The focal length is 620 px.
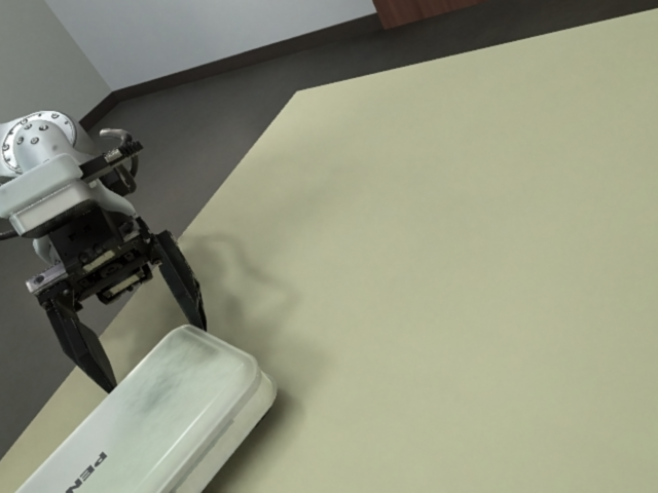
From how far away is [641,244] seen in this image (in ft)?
0.95

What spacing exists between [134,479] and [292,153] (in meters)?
0.33

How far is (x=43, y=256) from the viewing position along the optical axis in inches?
15.89

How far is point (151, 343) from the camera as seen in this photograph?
42.0cm

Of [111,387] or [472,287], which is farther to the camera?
[111,387]

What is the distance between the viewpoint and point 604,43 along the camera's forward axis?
1.438 feet

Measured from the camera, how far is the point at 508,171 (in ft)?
1.24

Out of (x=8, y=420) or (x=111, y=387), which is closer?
(x=111, y=387)

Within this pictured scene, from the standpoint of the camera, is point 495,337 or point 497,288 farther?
point 497,288

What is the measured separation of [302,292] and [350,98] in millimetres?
254

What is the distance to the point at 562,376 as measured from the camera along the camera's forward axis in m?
0.26

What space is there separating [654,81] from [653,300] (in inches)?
7.14

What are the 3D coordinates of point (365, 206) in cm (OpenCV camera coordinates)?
(2.5, -2.7, 42.3)

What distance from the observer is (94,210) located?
385mm

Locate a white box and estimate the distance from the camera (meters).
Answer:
[207,383], 0.306 meters

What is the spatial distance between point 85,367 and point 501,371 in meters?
0.23

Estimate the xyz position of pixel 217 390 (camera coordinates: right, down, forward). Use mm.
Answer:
(-54, 70, 299)

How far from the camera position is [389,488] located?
0.26 m
